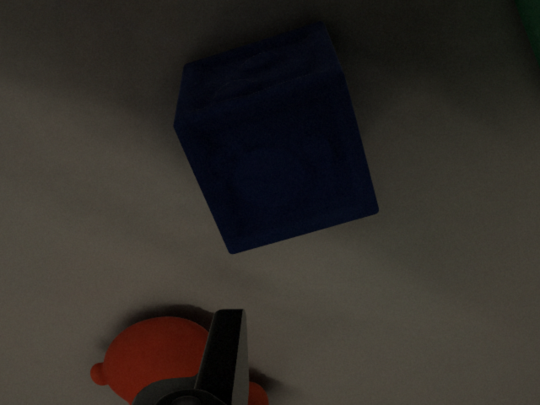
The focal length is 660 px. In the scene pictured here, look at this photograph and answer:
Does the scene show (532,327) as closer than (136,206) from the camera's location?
No

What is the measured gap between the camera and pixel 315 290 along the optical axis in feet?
1.014

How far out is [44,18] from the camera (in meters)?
0.236

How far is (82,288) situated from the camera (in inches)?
11.91

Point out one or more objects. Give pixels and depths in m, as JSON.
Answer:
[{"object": "blue block", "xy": [264, 164], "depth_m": 0.210}]

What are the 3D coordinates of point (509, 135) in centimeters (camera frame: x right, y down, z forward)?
(9.8, -2.7, 26.9)

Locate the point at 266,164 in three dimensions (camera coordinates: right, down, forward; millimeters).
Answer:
(-1, -12, 210)

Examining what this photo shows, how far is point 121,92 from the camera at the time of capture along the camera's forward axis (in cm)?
25.2

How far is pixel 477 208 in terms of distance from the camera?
0.288 m

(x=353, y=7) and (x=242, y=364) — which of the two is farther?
(x=353, y=7)

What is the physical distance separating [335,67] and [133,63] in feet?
0.282

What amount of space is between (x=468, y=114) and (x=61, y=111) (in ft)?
0.527

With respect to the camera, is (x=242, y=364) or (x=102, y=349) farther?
(x=102, y=349)

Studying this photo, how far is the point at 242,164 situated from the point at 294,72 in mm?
34

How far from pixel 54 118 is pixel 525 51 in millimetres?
183

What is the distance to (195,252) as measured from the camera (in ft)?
0.965

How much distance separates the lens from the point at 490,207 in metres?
0.288

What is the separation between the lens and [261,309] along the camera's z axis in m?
0.314
